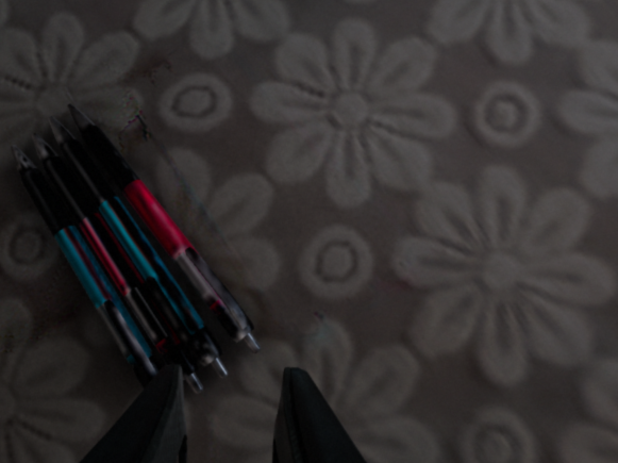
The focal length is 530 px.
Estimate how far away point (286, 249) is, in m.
0.233
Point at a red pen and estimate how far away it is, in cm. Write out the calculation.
Location: (149, 307)
Edge pixels: (87, 216), (200, 392)
Size in the image = √((200 − 87)² + (392 − 216)²) = 209 px
Physical size ≈ 9.0 cm
Distance = focal length × physical size ÷ size in the image = 530 × 9.0 ÷ 209 = 22.8 cm
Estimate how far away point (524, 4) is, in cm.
24.9
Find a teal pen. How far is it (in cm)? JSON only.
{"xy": [107, 301], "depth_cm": 22.1}
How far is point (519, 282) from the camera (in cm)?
22.4
